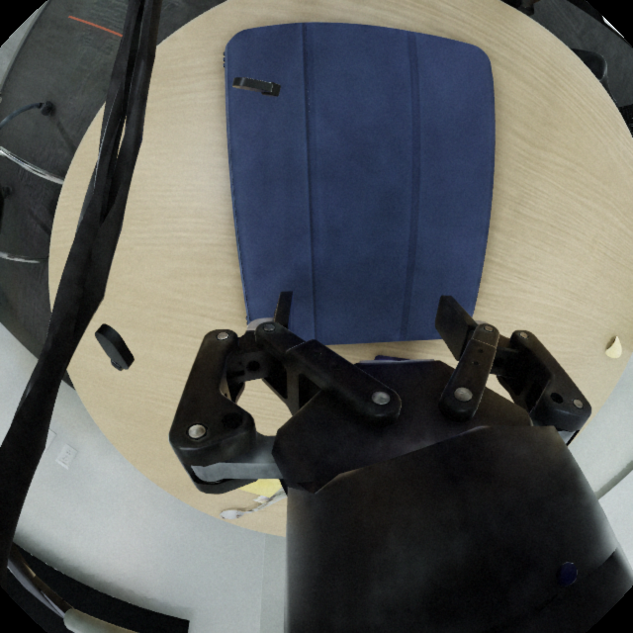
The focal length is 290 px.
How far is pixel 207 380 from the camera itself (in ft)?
0.278

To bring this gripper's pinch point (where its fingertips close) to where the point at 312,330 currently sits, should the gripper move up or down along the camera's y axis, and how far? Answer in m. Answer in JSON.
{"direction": "down", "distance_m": 0.023}

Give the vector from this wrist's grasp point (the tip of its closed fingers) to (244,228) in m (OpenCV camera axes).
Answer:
(-0.081, -0.051, 0.022)

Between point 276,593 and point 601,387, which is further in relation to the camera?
point 276,593

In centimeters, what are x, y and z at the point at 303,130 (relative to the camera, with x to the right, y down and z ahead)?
(-0.9, -12.2, 16.0)

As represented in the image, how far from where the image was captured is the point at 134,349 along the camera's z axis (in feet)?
0.851

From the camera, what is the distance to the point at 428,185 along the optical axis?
0.178m

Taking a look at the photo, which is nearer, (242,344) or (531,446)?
(531,446)

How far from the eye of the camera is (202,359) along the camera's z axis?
9.4cm

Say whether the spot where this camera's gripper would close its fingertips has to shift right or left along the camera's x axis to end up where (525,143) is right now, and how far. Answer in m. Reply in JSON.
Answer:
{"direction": "right", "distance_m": 0.148}

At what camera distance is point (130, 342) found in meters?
0.255

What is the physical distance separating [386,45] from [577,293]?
315mm

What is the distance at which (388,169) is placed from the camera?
17.4cm

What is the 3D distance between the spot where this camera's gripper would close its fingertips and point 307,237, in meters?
0.064

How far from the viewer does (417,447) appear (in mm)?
66

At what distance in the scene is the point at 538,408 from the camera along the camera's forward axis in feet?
0.250

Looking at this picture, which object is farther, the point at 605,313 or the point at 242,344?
the point at 605,313

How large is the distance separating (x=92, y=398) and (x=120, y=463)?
1.200 m

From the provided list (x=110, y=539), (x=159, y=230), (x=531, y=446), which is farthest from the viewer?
(x=110, y=539)

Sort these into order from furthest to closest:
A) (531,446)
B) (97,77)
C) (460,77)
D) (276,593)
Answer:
(276,593) → (97,77) → (460,77) → (531,446)

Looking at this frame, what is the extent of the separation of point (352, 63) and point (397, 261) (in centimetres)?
14.8

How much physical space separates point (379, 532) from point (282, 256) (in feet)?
0.623

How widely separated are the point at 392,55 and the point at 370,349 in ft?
0.799

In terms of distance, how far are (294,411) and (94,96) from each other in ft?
4.175

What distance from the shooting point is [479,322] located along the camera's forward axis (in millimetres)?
131

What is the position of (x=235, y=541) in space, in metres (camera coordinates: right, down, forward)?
(-0.433, 1.209, 1.164)

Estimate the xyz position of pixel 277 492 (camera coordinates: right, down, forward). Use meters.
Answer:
(-0.062, 0.278, 0.393)
